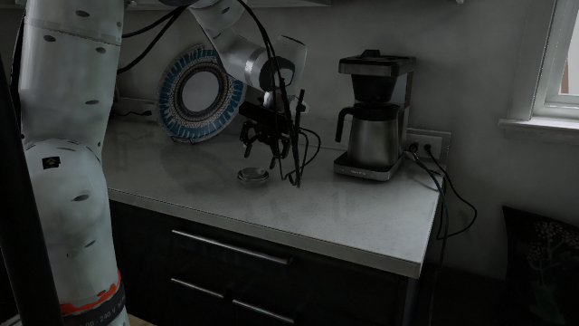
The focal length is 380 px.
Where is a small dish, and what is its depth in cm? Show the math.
Position in the image: (249, 175)
Edges: (241, 173), (265, 173)
Apparent size = 265 - 241 = 24 px
Physical size: about 6.7 cm
Distance = focal length * physical size / apparent size = 380 * 6.7 / 24 = 106.1 cm
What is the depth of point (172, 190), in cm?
104.2
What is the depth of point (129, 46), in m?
1.73
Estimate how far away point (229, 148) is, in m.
1.41
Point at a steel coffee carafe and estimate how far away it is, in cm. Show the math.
Position in the image: (376, 152)
Edges: (336, 132), (397, 136)
Apparent size = sqrt((397 - 336)^2 + (136 - 132)^2) = 61 px
Physical size: about 18.2 cm
Distance = focal length * physical size / apparent size = 380 * 18.2 / 61 = 113.4 cm
